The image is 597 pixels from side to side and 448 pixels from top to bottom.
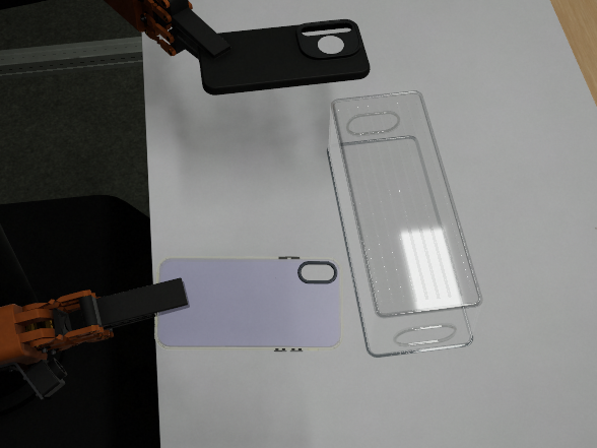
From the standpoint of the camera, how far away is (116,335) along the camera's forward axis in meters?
1.136

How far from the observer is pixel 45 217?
1245 millimetres

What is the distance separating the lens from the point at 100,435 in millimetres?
1059

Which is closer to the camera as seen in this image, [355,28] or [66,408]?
[355,28]

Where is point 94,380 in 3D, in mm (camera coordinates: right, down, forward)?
(-254, 195, 1100)

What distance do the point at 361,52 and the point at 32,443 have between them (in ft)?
1.971

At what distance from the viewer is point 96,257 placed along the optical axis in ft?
3.956

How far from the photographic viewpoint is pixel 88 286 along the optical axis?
1.179 m

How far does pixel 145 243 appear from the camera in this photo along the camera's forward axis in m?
1.219

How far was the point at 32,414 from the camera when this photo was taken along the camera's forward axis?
107.4 cm

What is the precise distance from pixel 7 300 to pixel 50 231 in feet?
0.893

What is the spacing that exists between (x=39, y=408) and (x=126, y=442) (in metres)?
0.120

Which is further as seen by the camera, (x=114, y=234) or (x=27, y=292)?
(x=114, y=234)

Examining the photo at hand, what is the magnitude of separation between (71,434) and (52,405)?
0.154ft

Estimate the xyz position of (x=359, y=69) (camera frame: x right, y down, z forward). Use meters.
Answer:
(0.060, -0.152, 0.873)

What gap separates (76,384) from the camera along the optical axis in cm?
109.7

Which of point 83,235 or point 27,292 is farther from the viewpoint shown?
point 83,235
